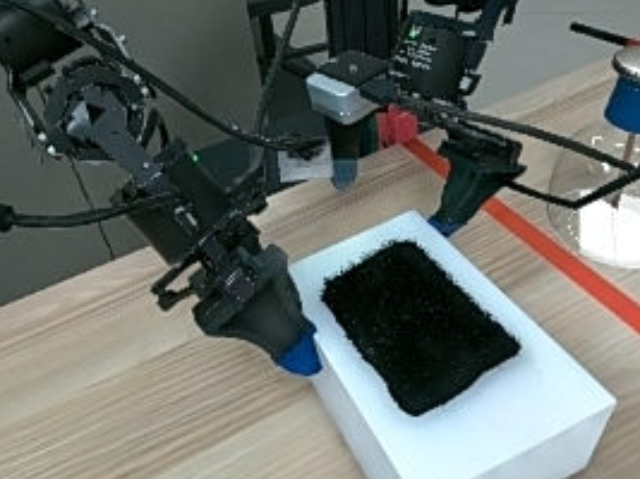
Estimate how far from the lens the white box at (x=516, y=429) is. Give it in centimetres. Roughly 29.5cm.
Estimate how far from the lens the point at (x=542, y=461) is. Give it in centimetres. Roughly 31.4cm.
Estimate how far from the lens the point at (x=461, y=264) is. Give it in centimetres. Roughly 36.3cm.
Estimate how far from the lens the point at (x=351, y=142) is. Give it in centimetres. Roughly 46.1cm.
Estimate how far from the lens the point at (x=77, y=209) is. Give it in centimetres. Roughly 112.0cm.
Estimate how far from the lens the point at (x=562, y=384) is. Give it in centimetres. Roughly 30.9cm.
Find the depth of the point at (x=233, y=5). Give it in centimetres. Looks like 98.3cm.
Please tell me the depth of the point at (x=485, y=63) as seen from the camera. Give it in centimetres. About 206.1cm from the camera.
